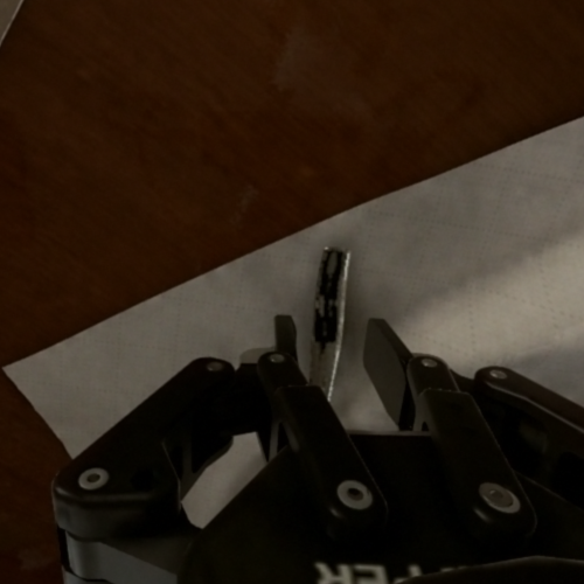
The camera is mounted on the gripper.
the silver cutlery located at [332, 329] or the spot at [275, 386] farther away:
the silver cutlery located at [332, 329]
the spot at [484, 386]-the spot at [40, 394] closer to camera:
the spot at [484, 386]
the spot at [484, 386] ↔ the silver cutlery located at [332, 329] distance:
0.075 m
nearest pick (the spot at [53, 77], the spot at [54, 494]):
the spot at [54, 494]
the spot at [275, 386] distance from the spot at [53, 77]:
0.145 m
